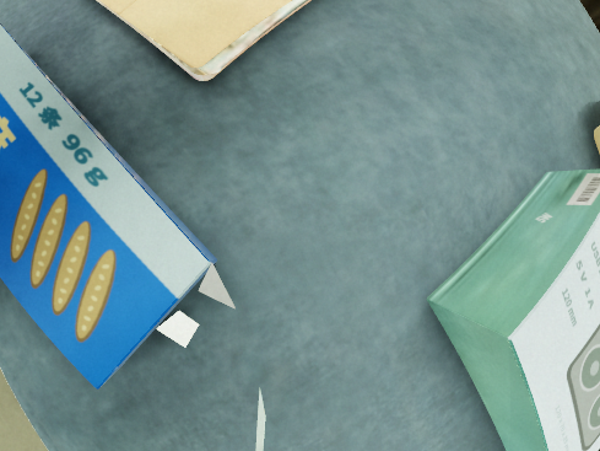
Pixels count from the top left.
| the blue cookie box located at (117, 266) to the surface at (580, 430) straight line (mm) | 310 |
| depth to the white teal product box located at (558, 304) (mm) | 157 |
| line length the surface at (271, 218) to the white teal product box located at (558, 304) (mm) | 175 |
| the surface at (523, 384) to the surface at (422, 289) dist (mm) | 89 |
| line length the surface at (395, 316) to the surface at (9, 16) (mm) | 377 |
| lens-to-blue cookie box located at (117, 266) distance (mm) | 148 |
